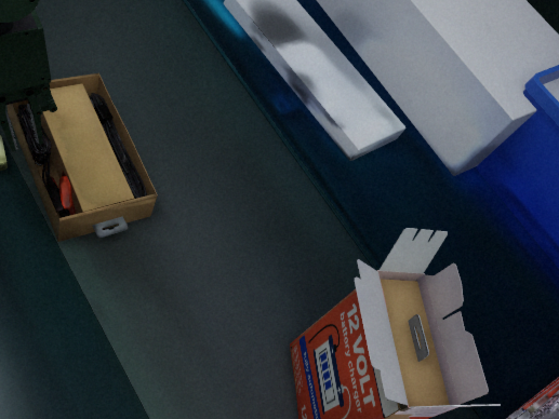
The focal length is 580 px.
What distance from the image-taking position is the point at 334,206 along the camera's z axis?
1106mm

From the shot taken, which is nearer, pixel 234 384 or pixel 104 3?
pixel 234 384

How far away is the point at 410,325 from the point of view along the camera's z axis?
2.297 ft

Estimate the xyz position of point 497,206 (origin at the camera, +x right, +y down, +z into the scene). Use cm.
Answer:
(45.7, -0.5, 126.0)

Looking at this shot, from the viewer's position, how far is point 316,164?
114.5 cm

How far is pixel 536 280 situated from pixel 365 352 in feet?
2.046

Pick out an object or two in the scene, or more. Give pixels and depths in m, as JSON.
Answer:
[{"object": "product package", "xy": [356, 393], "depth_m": 0.726}, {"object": "brown cardboard box", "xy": [65, 229], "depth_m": 0.855}]

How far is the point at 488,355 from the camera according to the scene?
105.1 centimetres

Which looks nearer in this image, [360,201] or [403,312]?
[403,312]

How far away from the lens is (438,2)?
1.228 m

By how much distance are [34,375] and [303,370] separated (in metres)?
0.382

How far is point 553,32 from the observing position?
1319mm

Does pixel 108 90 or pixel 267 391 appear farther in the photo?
pixel 108 90

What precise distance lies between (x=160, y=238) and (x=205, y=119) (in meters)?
0.279

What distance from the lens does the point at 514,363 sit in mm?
1063

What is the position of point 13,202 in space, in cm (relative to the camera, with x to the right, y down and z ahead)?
(-41.4, -1.1, 88.3)

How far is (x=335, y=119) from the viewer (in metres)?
1.165

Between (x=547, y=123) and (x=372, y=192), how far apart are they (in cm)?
34.9
